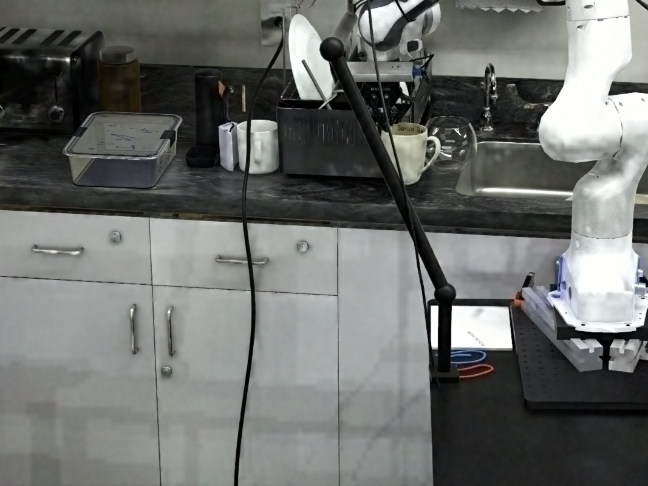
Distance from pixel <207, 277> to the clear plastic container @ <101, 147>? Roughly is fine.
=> Between the clear plastic container @ <101, 147> and pixel <207, 277>, the distance is 1 ft.
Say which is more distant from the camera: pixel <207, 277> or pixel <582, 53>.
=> Between pixel <207, 277> and pixel <582, 53>, the more distant from the lens is pixel <207, 277>.
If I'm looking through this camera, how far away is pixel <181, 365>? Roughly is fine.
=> Looking through the camera, pixel <181, 365> is about 14 ft away.
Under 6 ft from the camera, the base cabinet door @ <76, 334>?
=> nope
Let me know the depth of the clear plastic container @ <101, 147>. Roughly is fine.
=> The depth of the clear plastic container @ <101, 147> is 14 ft.
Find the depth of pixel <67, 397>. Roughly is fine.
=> In this image, the depth of pixel <67, 397> is roughly 14 ft.
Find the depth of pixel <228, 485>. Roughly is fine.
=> The estimated depth of pixel <228, 485> from the camera is 14 ft.
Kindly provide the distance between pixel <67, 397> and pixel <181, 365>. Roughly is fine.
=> Measured point to point, pixel <67, 397> and pixel <181, 365> are 1 ft apart.
